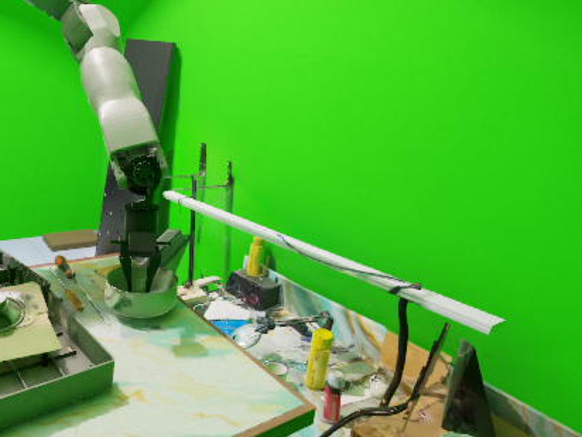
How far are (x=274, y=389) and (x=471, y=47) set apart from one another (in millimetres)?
1178

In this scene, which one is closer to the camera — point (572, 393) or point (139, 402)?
point (139, 402)

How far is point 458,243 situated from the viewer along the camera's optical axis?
5.153 ft

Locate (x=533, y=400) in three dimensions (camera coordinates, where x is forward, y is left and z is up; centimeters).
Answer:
(145.2, -66.2, -50.2)

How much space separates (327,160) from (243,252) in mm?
679

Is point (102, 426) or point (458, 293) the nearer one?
point (102, 426)

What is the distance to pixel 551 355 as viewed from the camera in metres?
1.406

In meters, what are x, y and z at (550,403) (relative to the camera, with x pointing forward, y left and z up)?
(1.420, -0.691, -0.498)

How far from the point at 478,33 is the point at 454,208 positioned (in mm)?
498

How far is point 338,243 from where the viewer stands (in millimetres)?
1926

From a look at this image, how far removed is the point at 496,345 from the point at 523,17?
2.949 ft

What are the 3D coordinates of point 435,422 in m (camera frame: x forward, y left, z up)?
(1.413, -0.390, -0.554)

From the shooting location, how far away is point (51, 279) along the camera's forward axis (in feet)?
3.113

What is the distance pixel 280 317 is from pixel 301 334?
0.152 m

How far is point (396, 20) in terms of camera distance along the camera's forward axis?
165.4 centimetres

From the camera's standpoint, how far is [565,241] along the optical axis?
4.443ft

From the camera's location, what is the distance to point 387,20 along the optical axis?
167.7cm

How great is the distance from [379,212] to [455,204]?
0.283 meters

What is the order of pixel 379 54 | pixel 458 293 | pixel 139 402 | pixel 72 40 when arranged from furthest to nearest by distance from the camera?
1. pixel 379 54
2. pixel 458 293
3. pixel 72 40
4. pixel 139 402

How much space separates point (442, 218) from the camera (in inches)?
62.99

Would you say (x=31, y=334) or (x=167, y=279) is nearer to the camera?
(x=31, y=334)

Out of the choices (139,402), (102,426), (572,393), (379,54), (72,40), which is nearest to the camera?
(102,426)

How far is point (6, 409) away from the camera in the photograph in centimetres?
56.2
